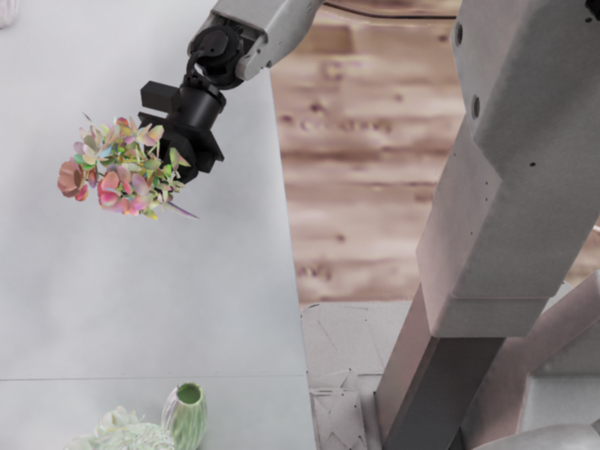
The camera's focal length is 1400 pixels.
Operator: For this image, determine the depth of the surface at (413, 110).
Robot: 3.23 m.
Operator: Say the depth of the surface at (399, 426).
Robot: 2.34 m.
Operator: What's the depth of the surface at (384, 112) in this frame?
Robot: 3.22 m.
